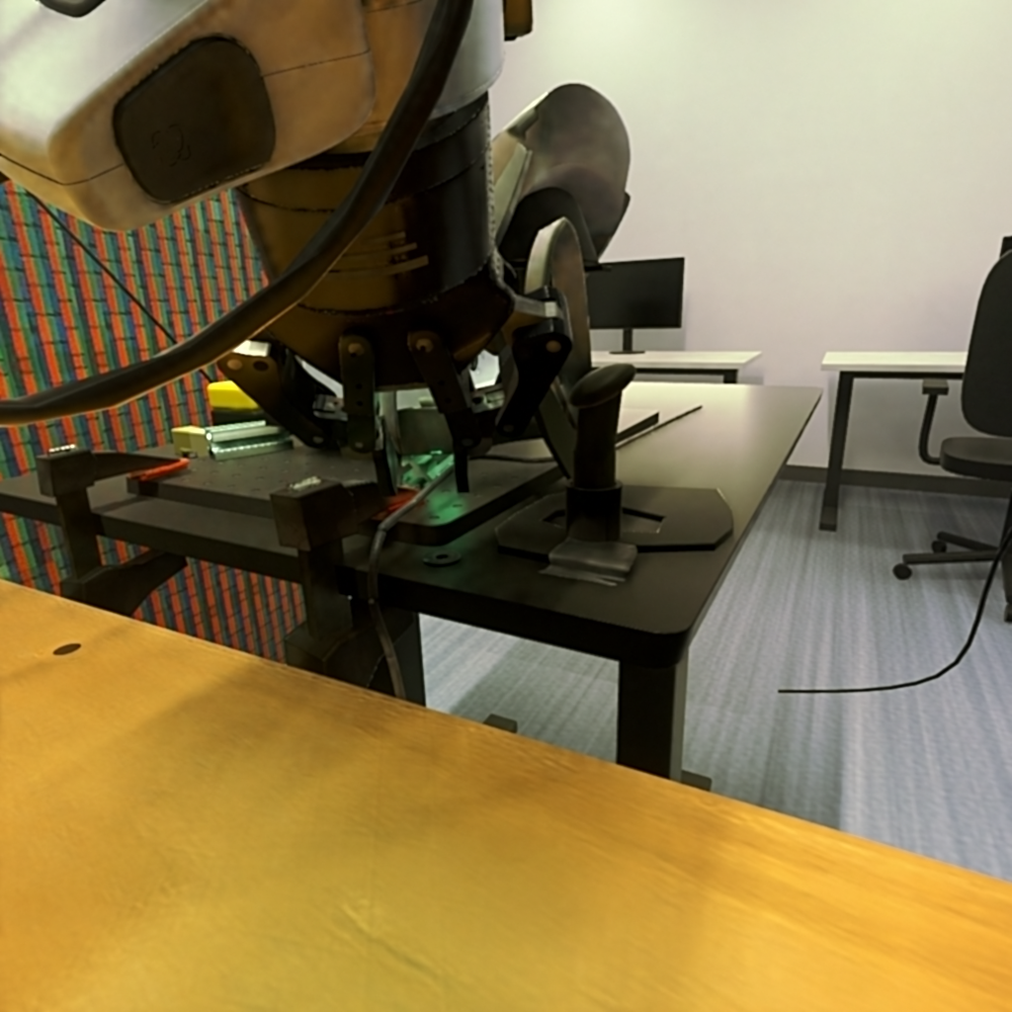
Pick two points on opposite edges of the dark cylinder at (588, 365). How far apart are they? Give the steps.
Physical size ~ 13.1 cm
Opposite edges: (553, 222), (615, 473)
Apparent size = sqrt((615 - 553)**2 + (473 - 222)**2) = 259 px
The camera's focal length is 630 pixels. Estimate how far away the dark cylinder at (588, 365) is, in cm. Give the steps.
Depth = focal length * physical size / apparent size = 630 * 13.1 / 259 = 31.9 cm
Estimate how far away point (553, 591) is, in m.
0.30
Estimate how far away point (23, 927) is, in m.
0.12
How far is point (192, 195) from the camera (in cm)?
12.9
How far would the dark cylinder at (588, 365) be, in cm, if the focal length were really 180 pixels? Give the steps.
Depth = focal length * physical size / apparent size = 180 * 13.1 / 259 = 9.1 cm
